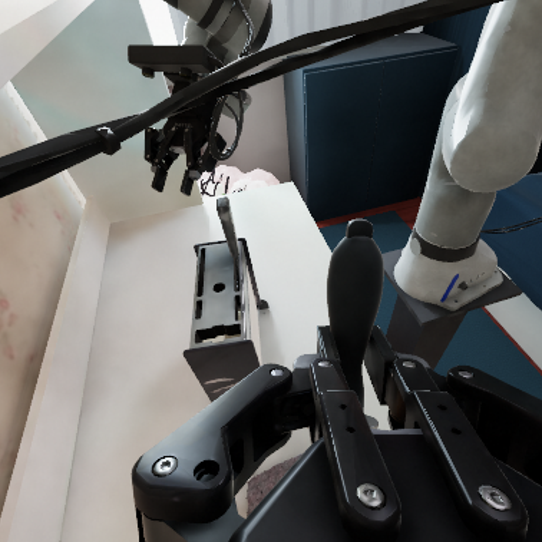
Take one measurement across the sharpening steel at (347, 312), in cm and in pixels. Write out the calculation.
True size ≈ 2.2 cm
Edge pixels: (328, 311), (377, 316)
Size in pixels = √((377 - 328)² + (316 - 311)²) = 49 px
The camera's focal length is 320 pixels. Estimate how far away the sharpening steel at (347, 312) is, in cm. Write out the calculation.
Distance = focal length × true size / size in pixels = 320 × 2.2 / 49 = 14.4 cm
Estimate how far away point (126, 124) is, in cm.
9.9
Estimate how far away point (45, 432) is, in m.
0.47
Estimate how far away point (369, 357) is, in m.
0.15
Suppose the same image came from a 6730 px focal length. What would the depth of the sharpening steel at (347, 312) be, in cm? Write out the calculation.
Distance = focal length × true size / size in pixels = 6730 × 2.2 / 49 = 302.2 cm
